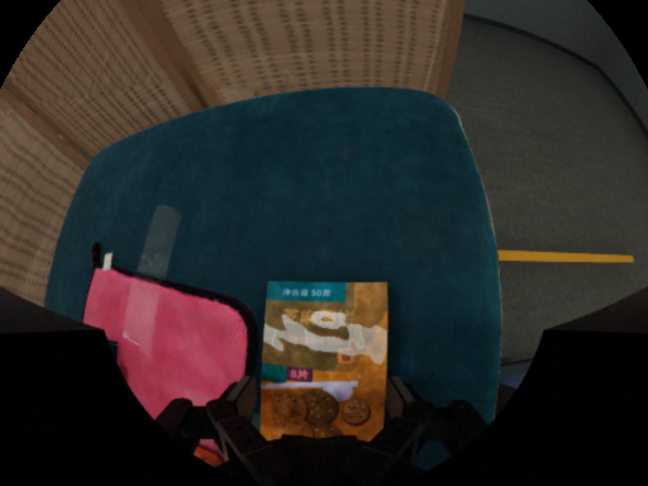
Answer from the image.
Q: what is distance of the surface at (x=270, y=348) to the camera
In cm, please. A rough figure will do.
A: It's about 16 cm away.
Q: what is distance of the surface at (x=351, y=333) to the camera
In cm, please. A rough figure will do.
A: It's about 15 cm away.
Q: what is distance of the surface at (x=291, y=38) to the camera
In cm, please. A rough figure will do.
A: It's about 30 cm away.
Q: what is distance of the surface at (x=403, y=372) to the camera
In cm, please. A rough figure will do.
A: It's about 16 cm away.
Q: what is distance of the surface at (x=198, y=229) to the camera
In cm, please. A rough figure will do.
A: It's about 23 cm away.
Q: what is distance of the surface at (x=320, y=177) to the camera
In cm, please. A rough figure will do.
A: It's about 23 cm away.
